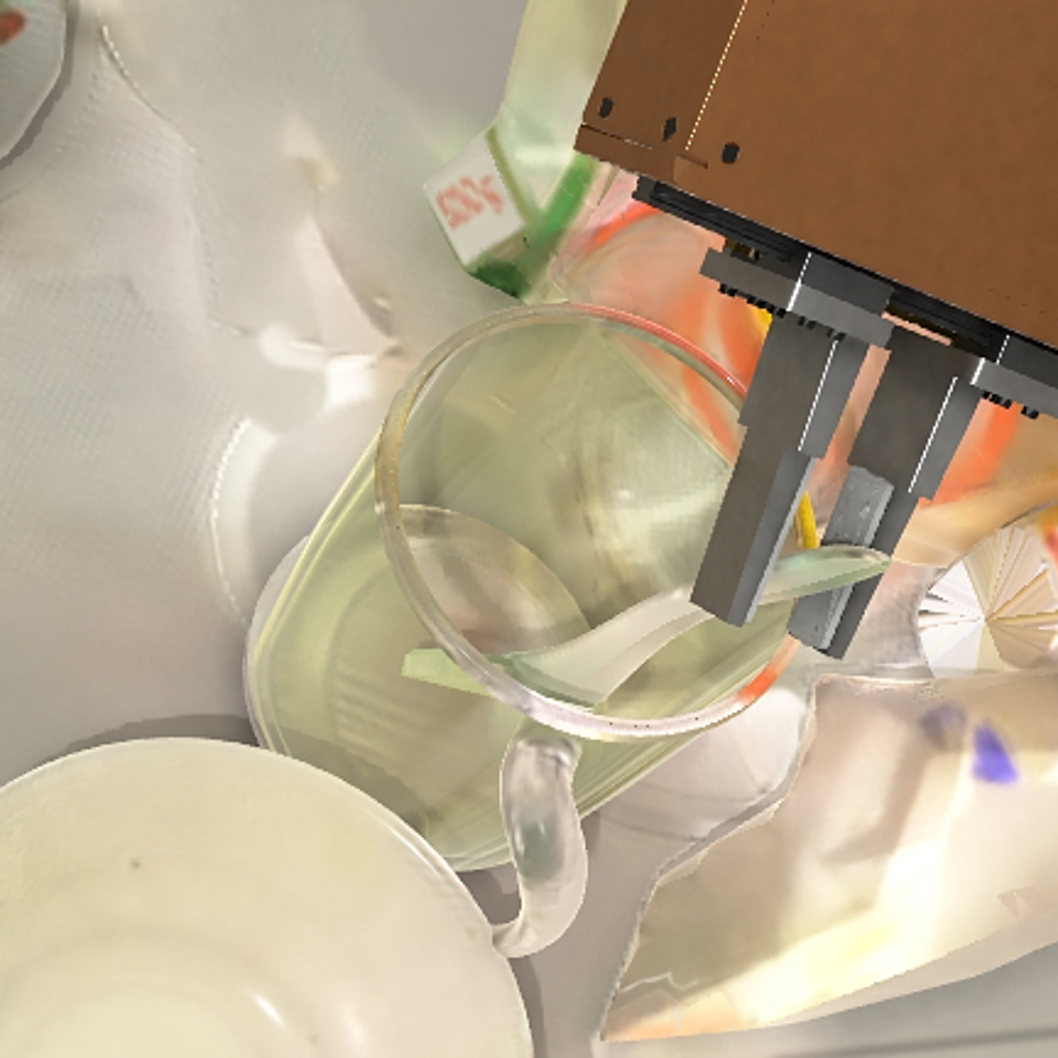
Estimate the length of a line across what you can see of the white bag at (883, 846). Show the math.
True size ≈ 8.4 cm
Edges: (859, 676), (904, 993)
Size in the image = sqrt((904 - 859)^2 + (993 - 676)^2) = 320 px
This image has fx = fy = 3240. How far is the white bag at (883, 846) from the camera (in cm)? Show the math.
Distance = focal length * true size / size in the image = 3240 * 8.4 / 320 = 85.0 cm
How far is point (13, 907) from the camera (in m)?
0.756
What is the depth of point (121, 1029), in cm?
77.6
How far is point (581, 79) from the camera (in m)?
0.857
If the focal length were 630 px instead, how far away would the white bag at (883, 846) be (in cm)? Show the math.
Distance = focal length * true size / size in the image = 630 * 8.4 / 320 = 16.5 cm
